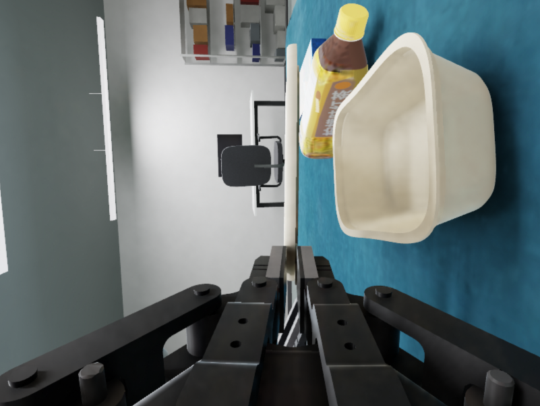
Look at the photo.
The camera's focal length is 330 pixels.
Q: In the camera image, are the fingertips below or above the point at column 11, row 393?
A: Above
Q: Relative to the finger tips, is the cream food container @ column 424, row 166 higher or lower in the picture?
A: Higher
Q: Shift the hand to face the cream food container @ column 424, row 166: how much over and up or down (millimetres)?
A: 108 mm to the right, then 33 mm up
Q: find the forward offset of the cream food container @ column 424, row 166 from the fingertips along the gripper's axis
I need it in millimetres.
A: Roughly 134 mm
